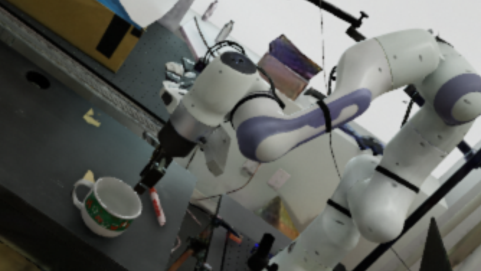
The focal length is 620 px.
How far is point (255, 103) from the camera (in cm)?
114.3
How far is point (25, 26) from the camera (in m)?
1.718
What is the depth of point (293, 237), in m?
2.970
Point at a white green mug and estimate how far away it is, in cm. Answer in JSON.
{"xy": [110, 193], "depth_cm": 142.7}
